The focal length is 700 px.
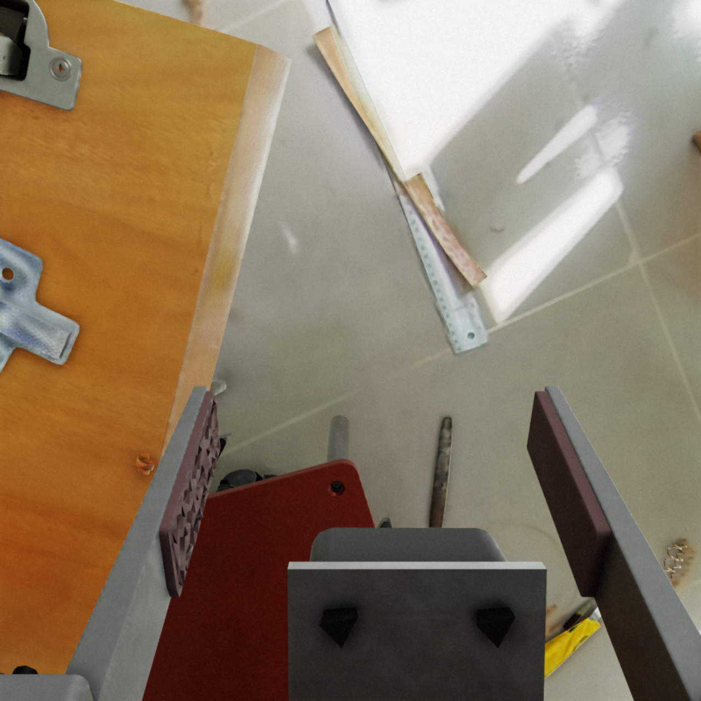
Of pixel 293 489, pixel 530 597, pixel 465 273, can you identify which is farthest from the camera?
pixel 465 273

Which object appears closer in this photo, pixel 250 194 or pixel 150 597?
pixel 150 597

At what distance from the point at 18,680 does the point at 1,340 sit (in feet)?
0.697

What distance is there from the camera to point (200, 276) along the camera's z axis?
280mm

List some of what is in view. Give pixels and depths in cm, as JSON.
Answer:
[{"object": "metal file", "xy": [435, 502], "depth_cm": 82.1}, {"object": "light brown strip", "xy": [326, 50], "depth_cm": 69.8}, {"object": "brown wooden strip", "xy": [441, 231], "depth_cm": 74.2}, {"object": "metal ruler", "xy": [434, 261], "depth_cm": 75.2}, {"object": "yellow utility knife", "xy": [553, 647], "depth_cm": 85.8}]

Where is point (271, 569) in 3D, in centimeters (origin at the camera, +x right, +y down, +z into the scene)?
(-6.2, 17.1, 54.5)

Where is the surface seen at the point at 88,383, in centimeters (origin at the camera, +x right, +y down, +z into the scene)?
(-10.9, 1.4, 29.2)

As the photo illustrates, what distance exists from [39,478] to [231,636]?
1.026ft

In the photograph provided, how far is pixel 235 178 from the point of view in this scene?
10.80 inches

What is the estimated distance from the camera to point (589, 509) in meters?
0.147

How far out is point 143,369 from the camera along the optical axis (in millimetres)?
290

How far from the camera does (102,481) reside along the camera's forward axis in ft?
0.995

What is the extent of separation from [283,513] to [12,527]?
0.249 meters

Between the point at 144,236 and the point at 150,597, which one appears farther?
the point at 144,236

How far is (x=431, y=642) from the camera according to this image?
0.241 feet

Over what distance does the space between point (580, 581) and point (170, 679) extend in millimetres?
513

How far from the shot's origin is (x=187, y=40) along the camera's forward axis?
0.258 m

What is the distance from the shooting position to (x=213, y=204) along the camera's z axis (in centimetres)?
27.3
